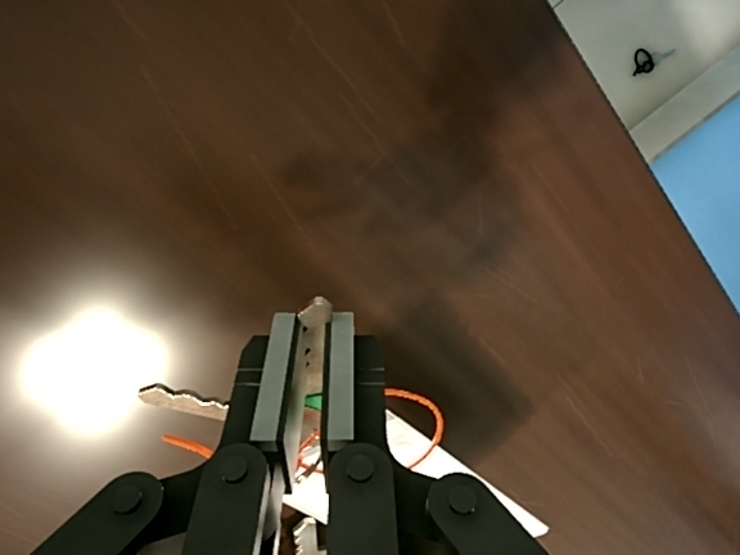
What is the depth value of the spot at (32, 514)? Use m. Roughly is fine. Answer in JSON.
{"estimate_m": 0.21}
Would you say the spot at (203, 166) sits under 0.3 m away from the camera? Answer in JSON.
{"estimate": true}
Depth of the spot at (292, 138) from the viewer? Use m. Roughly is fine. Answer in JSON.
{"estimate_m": 0.17}
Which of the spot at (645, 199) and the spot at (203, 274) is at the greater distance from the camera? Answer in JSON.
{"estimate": "spot at (645, 199)"}
